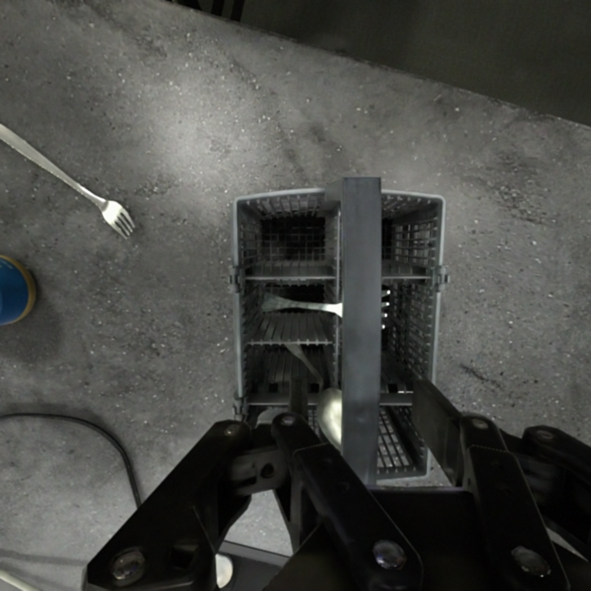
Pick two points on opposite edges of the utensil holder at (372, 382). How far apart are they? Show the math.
Actual size ~ 15.2 cm
Edge pixels: (233, 330), (438, 330)
Size in the image = 438 - 233 = 205 px
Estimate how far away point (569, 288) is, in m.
0.356
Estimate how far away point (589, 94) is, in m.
1.205
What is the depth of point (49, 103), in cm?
33.6
